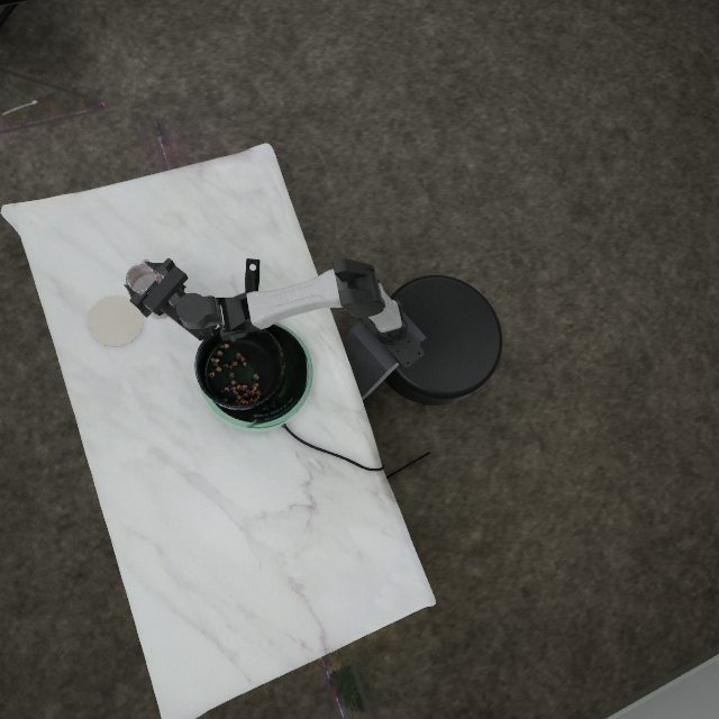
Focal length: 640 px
> Could you estimate how far the cream round coaster at (106, 319) is from the camera? Tell me briefly.
Roughly 1.52 m.
> Is the camera closer to the black saucepan at (256, 345) than to the surface at (175, 300)?
no
> How far does the surface at (572, 510) lie from the point of view of this shot? Tell me briefly.
Roughly 2.36 m from the viewpoint.
> Can you tell how far the surface at (372, 251) is from the camera? Tell me briefly.
Estimated at 2.48 m.
> Which is the closer of the two, the surface at (344, 484) or the surface at (549, 357)? Answer in a sentence.
The surface at (344, 484) is closest.
